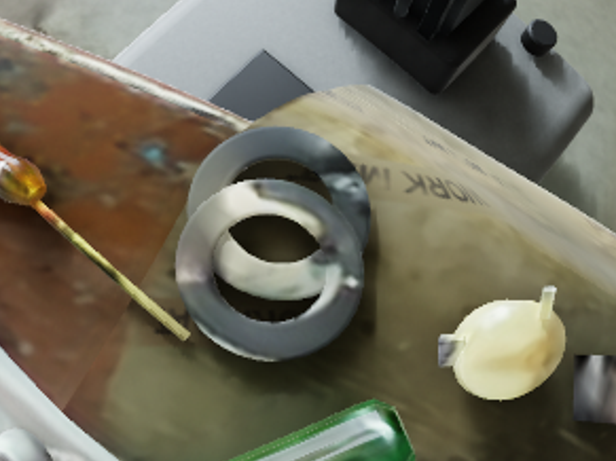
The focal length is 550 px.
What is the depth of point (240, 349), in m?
0.186
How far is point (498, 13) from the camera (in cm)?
49.9
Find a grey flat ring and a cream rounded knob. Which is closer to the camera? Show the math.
Grey flat ring: at (335, 259), depth ≈ 19.0 cm
Cream rounded knob: at (526, 347), depth ≈ 15.8 cm
Depths: 15.8 < 19.0
Closer to the camera: cream rounded knob
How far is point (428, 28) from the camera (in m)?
0.474
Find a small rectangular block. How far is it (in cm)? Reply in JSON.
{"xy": [602, 400], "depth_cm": 16.9}
